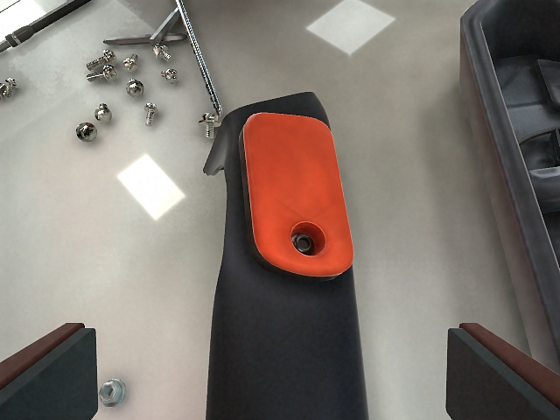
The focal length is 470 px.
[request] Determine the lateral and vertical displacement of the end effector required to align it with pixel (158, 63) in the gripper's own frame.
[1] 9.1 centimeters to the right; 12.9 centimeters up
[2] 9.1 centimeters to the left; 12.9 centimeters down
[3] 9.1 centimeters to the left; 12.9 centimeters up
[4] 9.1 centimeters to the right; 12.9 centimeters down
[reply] 3
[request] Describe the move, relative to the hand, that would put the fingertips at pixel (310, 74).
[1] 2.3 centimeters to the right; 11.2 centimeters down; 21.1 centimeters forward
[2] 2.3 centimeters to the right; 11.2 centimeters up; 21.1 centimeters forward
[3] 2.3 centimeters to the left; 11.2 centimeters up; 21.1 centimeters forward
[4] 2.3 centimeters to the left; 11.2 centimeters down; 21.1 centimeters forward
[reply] 2
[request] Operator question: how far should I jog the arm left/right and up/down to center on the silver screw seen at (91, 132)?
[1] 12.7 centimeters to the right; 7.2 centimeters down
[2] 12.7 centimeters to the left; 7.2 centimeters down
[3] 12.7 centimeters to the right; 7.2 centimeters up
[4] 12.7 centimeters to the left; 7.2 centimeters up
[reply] 4
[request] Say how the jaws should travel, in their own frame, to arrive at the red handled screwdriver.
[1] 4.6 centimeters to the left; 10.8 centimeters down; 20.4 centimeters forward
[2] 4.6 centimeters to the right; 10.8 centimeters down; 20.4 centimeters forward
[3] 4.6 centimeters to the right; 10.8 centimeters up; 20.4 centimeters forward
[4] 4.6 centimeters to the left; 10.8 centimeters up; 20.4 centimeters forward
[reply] 4
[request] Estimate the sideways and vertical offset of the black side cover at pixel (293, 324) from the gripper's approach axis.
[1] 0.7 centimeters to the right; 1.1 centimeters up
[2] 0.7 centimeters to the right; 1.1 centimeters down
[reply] 2
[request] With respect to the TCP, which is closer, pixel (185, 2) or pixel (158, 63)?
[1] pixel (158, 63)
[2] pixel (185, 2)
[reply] 1
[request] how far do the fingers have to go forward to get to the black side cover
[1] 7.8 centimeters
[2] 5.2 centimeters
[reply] 2
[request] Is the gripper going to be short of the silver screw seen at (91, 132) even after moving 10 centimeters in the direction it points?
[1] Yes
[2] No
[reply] 1
